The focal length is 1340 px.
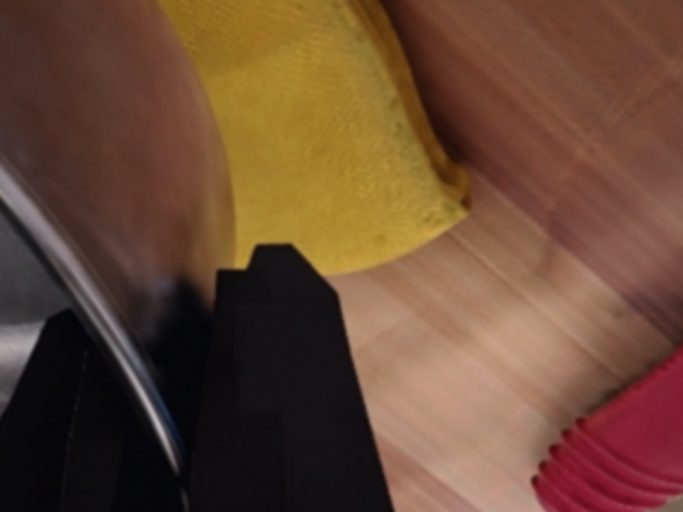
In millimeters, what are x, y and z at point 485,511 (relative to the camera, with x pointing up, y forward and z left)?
(-50, 266, -28)

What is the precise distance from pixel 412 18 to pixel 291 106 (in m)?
0.022

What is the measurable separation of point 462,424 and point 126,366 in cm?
15.0

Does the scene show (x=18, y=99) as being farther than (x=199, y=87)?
No

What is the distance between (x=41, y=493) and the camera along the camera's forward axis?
114mm

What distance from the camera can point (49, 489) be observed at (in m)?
0.114

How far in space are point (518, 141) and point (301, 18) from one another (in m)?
0.042

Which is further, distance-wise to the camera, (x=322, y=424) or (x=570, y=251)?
(x=570, y=251)

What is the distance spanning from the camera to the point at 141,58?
0.419ft

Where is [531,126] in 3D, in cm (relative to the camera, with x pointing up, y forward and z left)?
(1.9, 20.2, -2.8)

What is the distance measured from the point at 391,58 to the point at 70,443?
9.6 cm

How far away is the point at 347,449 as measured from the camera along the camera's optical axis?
0.380 ft

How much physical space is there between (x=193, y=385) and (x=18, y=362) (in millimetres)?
69

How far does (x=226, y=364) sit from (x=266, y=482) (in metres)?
0.015

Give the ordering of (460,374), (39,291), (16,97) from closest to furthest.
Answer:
(16,97)
(39,291)
(460,374)

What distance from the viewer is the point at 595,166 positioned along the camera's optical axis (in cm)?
20.5

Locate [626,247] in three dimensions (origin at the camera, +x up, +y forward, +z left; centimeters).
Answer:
(0.1, 21.4, -4.5)

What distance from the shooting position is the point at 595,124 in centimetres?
20.0

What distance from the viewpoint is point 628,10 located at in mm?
186

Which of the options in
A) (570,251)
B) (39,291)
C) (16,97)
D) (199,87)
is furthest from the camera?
(570,251)

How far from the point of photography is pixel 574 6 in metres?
0.187

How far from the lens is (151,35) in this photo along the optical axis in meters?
0.131

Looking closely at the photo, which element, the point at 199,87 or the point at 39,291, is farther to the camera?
the point at 39,291
